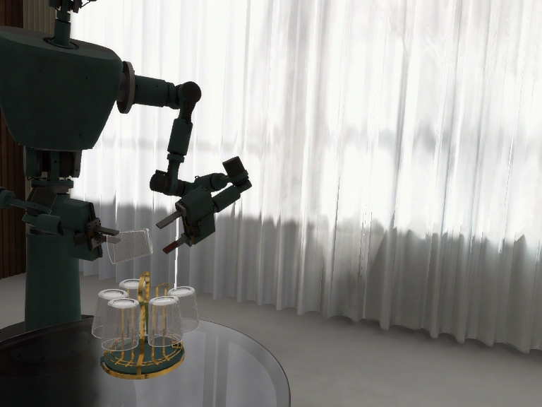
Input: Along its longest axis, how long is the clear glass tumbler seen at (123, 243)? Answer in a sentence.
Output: It's about 114 mm long.
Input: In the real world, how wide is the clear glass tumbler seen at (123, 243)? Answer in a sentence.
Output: I'd put it at 71 mm.
